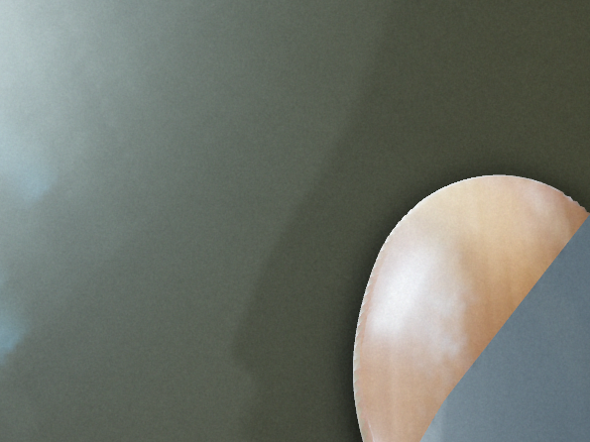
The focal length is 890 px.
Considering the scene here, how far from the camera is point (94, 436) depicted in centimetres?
12.9

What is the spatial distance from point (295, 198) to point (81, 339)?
41 mm

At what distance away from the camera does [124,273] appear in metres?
0.143

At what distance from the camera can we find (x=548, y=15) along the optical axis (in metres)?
0.165

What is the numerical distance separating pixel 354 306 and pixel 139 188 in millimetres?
43

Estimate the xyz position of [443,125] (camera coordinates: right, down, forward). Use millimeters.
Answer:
(26, -16, 153)

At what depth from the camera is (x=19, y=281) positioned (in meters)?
0.143

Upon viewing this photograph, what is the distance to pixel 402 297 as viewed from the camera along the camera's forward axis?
0.124 metres

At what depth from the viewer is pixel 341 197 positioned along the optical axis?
147 mm

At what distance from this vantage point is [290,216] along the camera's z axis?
5.75 inches

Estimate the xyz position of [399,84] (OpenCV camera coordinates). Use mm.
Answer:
(19, -24, 159)

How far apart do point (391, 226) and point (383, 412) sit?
3.6 centimetres

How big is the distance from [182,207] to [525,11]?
73mm

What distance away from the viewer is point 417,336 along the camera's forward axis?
0.391 feet

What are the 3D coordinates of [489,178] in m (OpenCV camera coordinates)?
(0.031, -0.007, 0.140)

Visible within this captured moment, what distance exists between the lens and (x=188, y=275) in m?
0.142

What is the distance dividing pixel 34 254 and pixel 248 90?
4.7 cm
